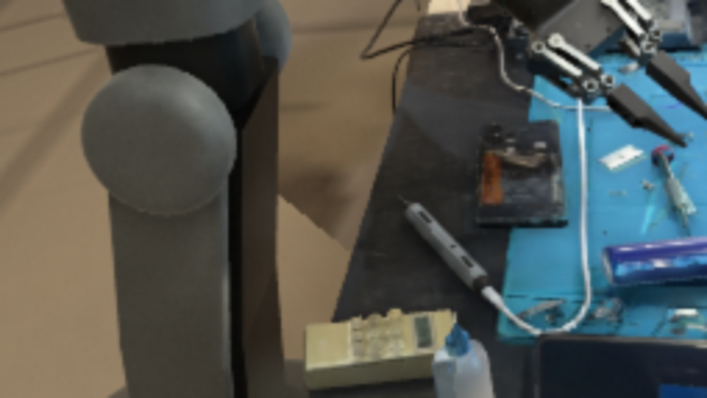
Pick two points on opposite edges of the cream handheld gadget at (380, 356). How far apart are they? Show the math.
Actual size ≈ 5.1 cm
Opposite edges: (376, 314), (383, 381)
Apparent size = √((383 − 376)² + (381 − 314)²) = 67 px
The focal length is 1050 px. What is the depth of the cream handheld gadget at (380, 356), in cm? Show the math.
Depth = focal length × actual size ÷ apparent size = 1050 × 5.1 ÷ 67 = 79.9 cm
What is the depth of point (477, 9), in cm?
129.9
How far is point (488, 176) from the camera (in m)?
0.96
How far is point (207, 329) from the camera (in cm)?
105.3
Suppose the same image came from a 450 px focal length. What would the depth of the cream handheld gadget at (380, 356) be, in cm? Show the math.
Depth = focal length × actual size ÷ apparent size = 450 × 5.1 ÷ 67 = 34.3 cm
